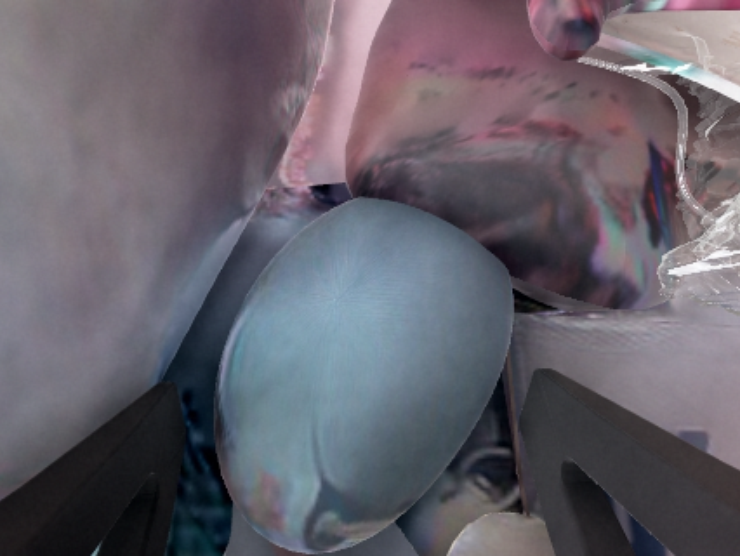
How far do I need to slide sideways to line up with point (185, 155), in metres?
The lateral move that lines the hand up with point (185, 155) is 0.03 metres left.
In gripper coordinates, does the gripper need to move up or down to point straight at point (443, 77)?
For pointing at point (443, 77), the required vertical shift in the gripper's frame is up.
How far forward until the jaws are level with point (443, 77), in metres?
Counting only the direction the gripper points, point (443, 77) is ahead of the jaw tips by 0.03 metres.
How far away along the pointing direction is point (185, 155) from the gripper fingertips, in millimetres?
Along the gripper's pointing direction, point (185, 155) lies ahead of the fingertips by 8 millimetres.
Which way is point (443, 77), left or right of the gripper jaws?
For alignment with point (443, 77), the direction of travel is right.
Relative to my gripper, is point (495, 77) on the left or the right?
Measured against the claw, point (495, 77) lies right.
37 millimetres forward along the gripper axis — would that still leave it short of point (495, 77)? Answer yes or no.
no
